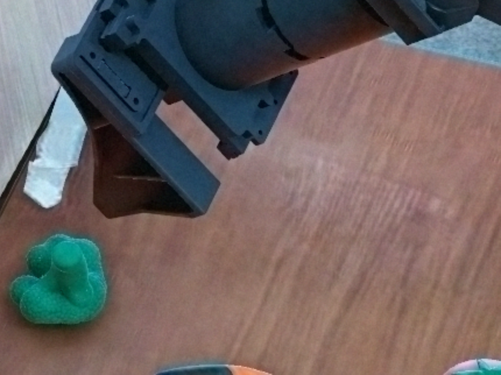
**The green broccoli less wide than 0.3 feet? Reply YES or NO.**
YES

